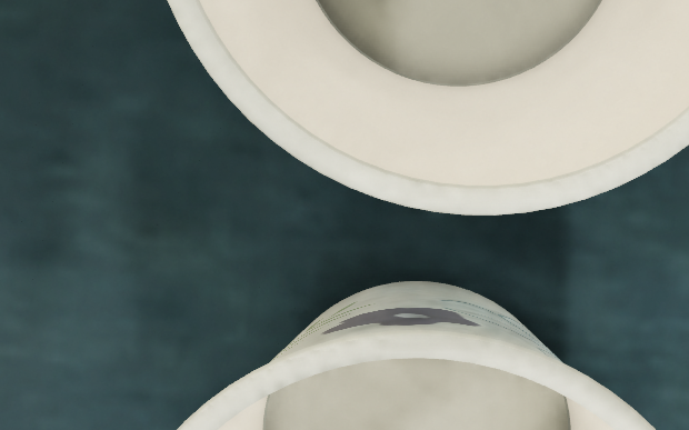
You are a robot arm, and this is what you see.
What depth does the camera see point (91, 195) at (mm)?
around 222 mm
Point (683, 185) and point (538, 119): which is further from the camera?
point (683, 185)
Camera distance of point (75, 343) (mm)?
around 226 mm
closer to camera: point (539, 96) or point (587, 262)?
point (539, 96)
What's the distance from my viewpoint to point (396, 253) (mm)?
around 220 mm
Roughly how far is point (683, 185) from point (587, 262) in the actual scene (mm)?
around 21 mm
